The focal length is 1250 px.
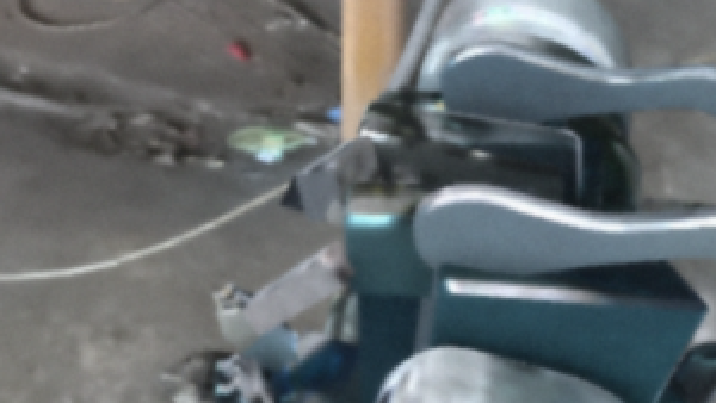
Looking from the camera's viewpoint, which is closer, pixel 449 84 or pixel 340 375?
pixel 449 84

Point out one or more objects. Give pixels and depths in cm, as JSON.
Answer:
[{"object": "green wrapper", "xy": [261, 149], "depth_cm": 207.8}]

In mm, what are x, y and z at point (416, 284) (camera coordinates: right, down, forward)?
(16, 23, 338)

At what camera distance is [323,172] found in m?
0.36

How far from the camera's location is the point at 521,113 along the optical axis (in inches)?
14.66

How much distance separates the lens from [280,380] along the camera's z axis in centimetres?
43.0

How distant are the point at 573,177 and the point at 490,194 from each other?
0.05 meters

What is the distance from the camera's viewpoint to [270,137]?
6.892 feet

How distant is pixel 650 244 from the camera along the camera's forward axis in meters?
0.30

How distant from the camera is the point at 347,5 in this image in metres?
1.93

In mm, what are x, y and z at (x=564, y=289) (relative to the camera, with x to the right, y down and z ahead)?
(52, 22, 312)

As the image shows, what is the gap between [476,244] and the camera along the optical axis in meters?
0.32

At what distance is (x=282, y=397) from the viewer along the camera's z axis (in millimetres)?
421

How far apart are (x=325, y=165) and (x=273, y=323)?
0.164 ft

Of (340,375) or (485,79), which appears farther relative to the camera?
(340,375)

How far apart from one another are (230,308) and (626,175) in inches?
5.45

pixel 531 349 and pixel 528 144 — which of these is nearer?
pixel 531 349

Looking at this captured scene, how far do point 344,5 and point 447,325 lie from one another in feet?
5.39
